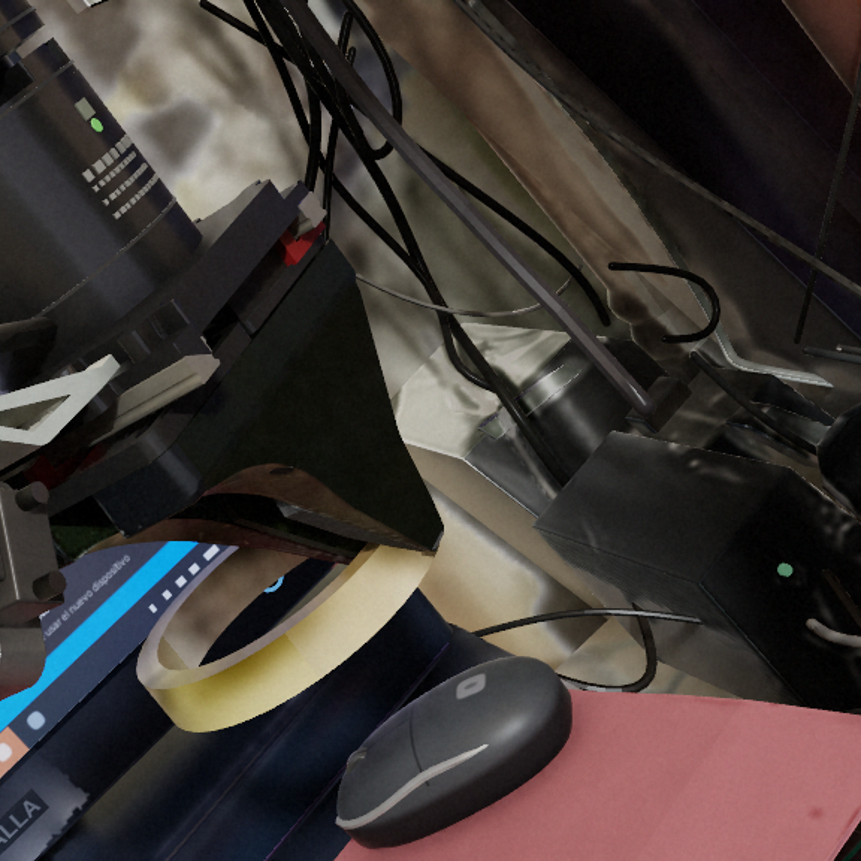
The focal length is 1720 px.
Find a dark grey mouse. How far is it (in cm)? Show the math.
Location: (392, 788)
Edge pixels: (337, 825), (563, 683)
Size in the image = √((563 − 337)² + (825 − 683)²) = 267 px
True size ≈ 9.6 cm
Distance = focal length × true size / size in the image = 1720 × 9.6 / 267 = 61.8 cm
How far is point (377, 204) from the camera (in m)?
1.014
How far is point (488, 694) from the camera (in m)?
0.590
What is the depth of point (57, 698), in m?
0.694
